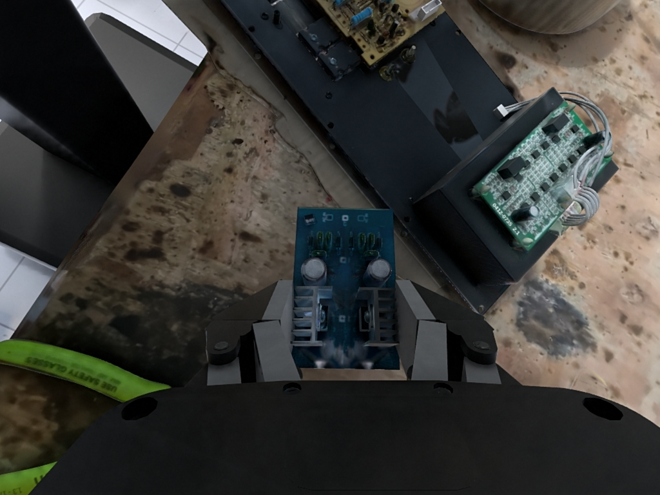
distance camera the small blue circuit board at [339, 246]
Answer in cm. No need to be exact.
17 cm

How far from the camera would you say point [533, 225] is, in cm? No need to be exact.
20 cm

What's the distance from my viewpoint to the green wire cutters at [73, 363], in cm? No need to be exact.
18 cm

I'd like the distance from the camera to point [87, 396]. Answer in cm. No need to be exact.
19 cm

